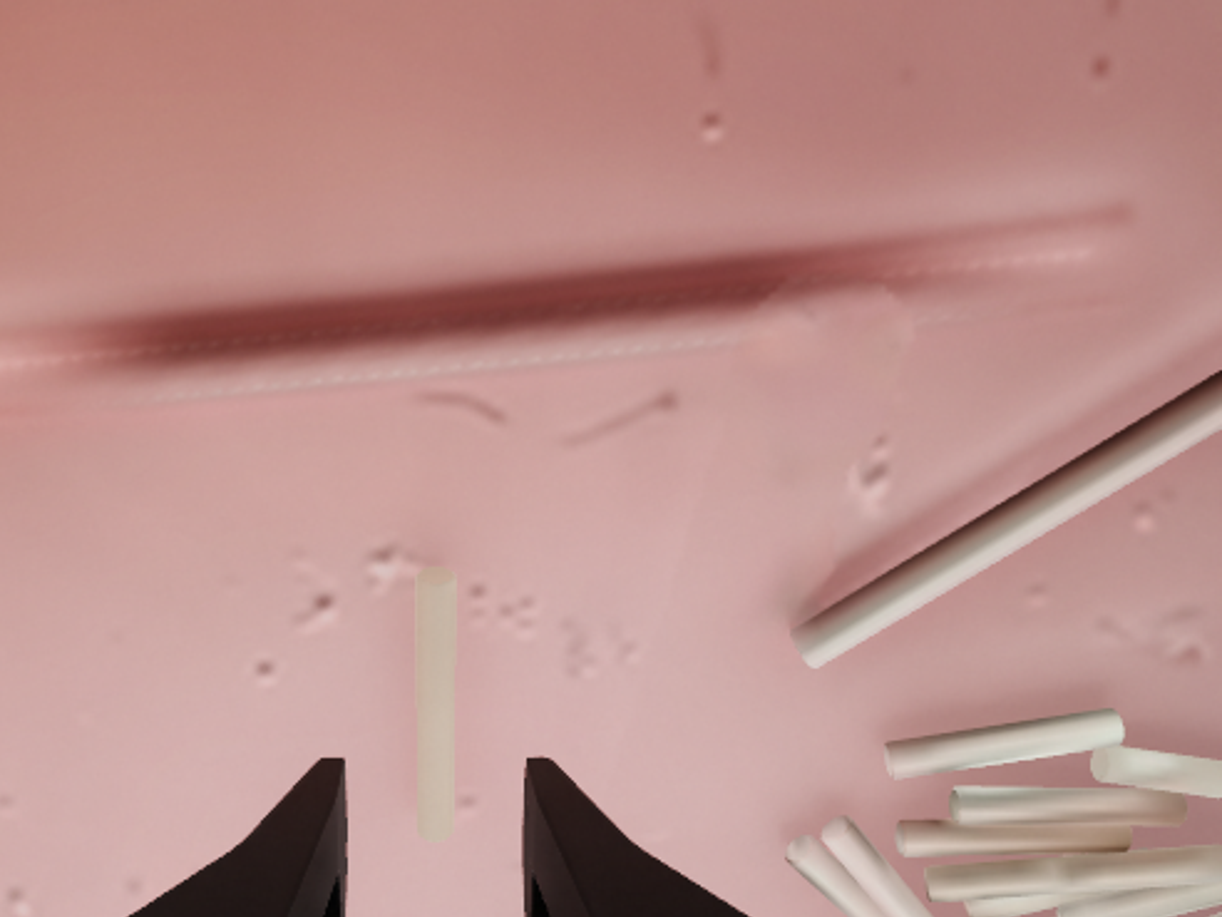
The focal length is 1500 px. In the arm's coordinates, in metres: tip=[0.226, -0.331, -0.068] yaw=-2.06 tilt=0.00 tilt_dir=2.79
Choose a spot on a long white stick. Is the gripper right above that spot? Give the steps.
Long white stick: at (1027, 510)
Where the gripper would land: (434, 723)
Offset right in the image: about 0.070 m
Offset up in the image: about 0.030 m
Image right, in the arm's axes = (cos(yaw), sin(yaw)) = (cos(-2.06), sin(-2.06)) = (-0.470, -0.883)
Image up, in the arm's axes = (-sin(yaw), cos(yaw)) = (0.883, -0.470)
Move = offset right * image right + offset up * image up = 0.070 * (-0.470, -0.883) + 0.030 * (0.883, -0.470) = (-0.006, -0.076) m
New position = tip + move = (0.226, -0.331) + (-0.006, -0.076) = (0.220, -0.407) m
Distance to move = sqrt((-0.006)^2 + (-0.076)^2) = 0.076 m
Lined up (within 0.02 m)? 0.076 >= 0.02, so no
